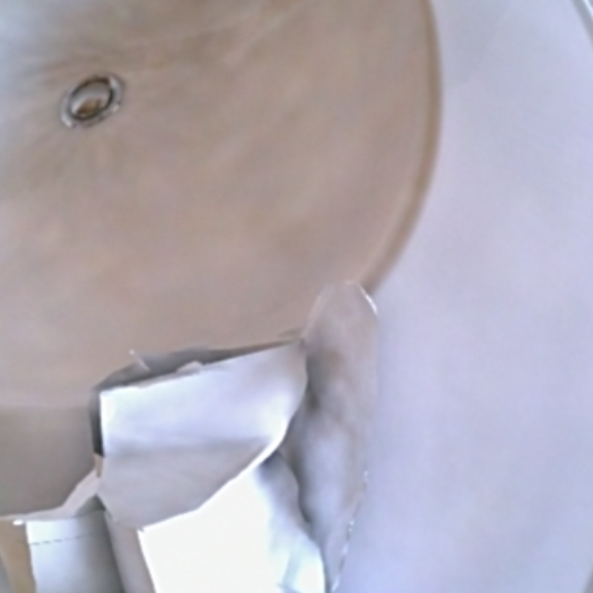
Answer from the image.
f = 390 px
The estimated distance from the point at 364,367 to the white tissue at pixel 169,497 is 0.04 metres.
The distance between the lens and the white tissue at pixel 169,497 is 0.06 metres.
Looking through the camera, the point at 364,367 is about 0.07 metres away.
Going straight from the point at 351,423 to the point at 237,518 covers 0.03 metres.
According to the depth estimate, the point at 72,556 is 0.05 metres from the camera.
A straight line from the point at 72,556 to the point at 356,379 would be 0.06 metres long.
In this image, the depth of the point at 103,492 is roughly 0.05 metres.
